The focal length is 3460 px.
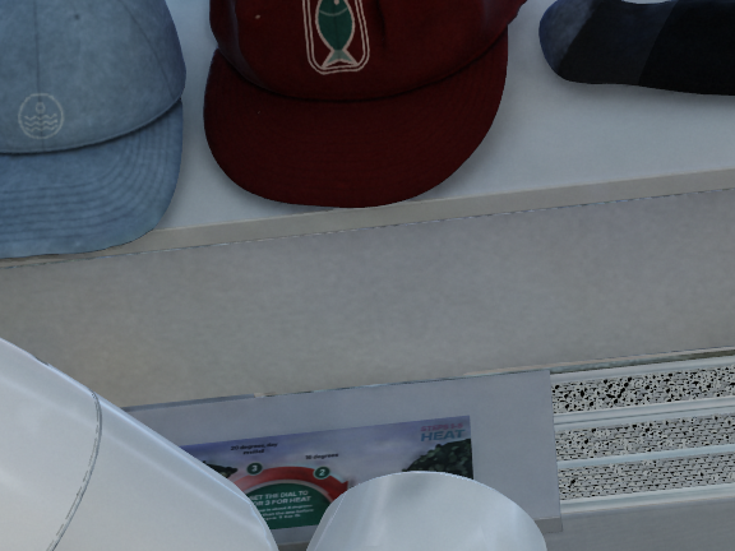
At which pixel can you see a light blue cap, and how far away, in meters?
(8, 89), 2.081 meters

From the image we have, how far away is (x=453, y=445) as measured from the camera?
2.149 meters

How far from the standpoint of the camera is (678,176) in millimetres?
2047

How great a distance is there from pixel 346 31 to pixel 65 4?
6.68 inches

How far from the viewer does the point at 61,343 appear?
2.169 meters

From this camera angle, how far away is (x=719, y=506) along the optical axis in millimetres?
2098

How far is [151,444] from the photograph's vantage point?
1233mm

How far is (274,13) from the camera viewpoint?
6.814 ft

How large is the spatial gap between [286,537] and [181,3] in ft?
1.168

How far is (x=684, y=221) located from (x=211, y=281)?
29.3 centimetres

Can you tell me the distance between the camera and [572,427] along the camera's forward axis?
2.149m

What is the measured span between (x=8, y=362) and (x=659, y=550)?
980 millimetres

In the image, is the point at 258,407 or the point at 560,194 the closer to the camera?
the point at 560,194

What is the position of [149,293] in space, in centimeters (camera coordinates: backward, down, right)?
(-213.8, 1.1, -13.5)

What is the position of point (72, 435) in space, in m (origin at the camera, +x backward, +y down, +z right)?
(-1.202, 0.056, -0.103)

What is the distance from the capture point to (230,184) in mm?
2092
